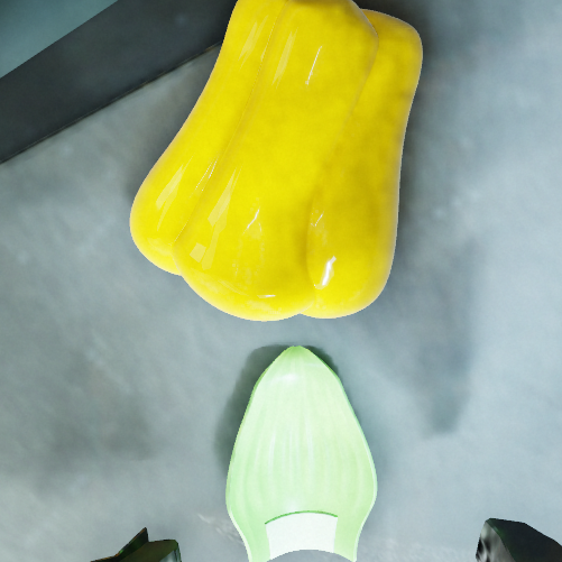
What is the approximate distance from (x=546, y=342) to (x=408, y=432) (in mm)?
37

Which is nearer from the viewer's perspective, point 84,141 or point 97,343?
point 84,141

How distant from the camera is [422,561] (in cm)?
16.7

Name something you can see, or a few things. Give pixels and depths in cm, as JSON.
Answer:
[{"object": "green leaf", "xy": [291, 477], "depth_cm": 15.4}]

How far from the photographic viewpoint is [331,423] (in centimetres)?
14.7

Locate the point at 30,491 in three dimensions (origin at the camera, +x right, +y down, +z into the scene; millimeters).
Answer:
(-58, 49, 164)

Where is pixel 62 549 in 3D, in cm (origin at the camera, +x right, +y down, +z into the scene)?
(-5.3, 6.5, 17.1)

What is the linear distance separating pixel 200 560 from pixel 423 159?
0.115m

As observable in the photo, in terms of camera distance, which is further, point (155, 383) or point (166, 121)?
point (155, 383)

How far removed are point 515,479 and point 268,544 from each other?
2.38 inches

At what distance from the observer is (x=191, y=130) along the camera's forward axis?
112 millimetres

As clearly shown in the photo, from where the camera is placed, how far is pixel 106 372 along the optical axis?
0.486 ft

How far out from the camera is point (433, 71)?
0.377 feet

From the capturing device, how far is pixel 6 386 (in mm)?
151

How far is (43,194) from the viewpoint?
0.130 meters

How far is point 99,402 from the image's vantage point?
5.97 inches

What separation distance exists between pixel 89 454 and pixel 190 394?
0.029 metres
